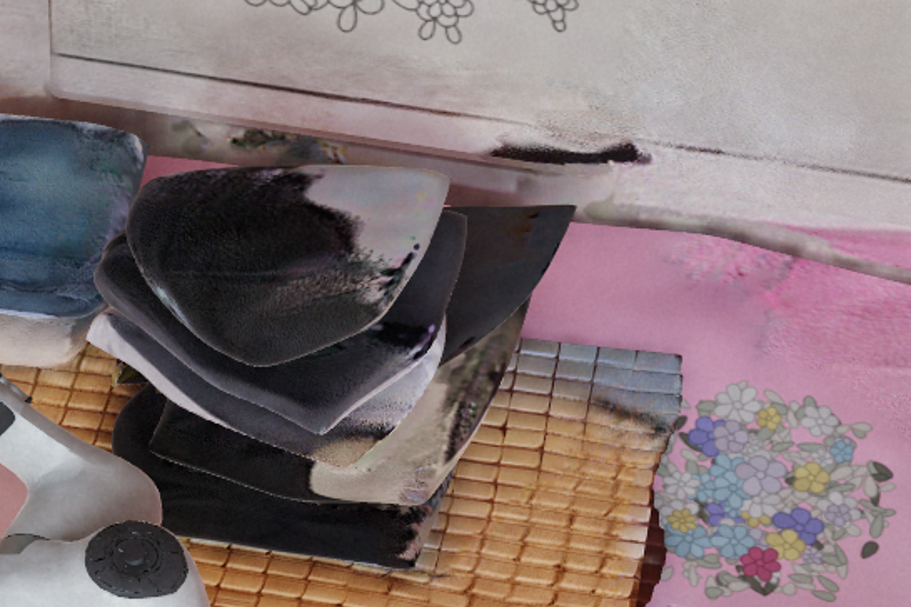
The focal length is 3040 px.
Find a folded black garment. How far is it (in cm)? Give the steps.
Location: (257, 267)
Opposite edges: (138, 265), (416, 265)
Size in pixels = 416 - 138 = 278 px
Real size ≈ 23.7 cm
Depth = focal length × real size / size in pixels = 3040 × 23.7 / 278 = 259.2 cm
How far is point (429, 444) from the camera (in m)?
2.655
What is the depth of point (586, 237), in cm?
294.8
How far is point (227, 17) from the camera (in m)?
2.889
